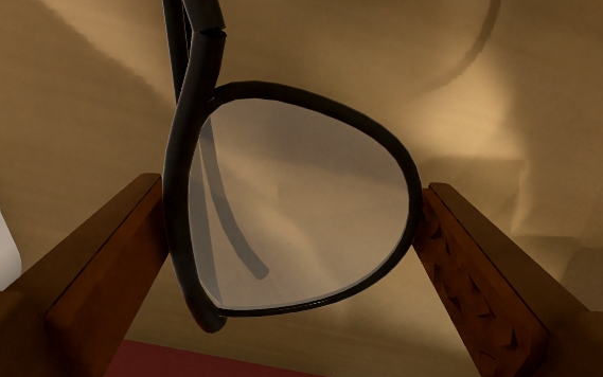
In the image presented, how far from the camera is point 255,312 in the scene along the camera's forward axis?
7.7 cm

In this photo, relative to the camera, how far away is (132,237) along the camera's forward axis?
46 millimetres

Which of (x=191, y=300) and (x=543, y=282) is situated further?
(x=191, y=300)

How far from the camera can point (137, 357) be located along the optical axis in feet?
0.501

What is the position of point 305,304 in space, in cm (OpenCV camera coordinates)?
(0.1, 2.8, 7.6)

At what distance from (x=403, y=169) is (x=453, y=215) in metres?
0.012

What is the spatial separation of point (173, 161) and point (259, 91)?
17 millimetres

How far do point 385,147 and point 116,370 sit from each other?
165mm

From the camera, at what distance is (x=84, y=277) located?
0.038m

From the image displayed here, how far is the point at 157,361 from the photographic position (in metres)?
0.154

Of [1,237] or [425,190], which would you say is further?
[1,237]

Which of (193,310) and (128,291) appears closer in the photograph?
(128,291)

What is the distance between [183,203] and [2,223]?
0.408 feet

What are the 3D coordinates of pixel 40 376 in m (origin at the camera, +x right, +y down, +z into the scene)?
(-0.028, 0.020, 0.033)

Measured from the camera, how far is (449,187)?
2.54 inches

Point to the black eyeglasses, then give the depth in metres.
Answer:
(364, 222), 0.060 metres

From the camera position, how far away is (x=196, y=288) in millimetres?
66

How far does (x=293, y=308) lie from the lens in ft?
0.251
